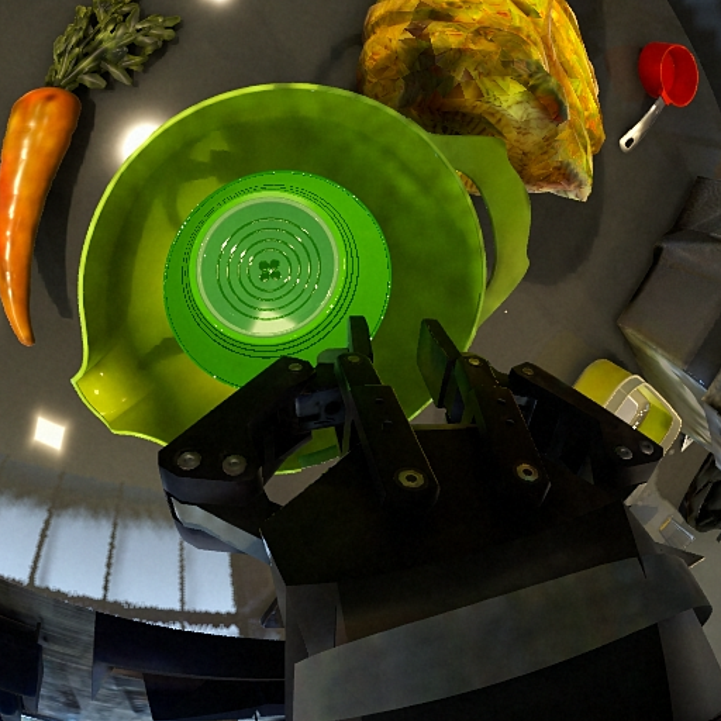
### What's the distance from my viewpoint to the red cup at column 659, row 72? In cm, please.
21.5 centimetres

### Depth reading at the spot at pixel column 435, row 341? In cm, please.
14.9 centimetres

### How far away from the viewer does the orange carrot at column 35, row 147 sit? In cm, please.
12.9 centimetres

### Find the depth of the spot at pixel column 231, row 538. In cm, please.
7.8 centimetres

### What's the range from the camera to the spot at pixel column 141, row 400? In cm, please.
18.3 centimetres

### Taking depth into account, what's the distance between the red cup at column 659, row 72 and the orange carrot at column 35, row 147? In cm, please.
45.5 centimetres

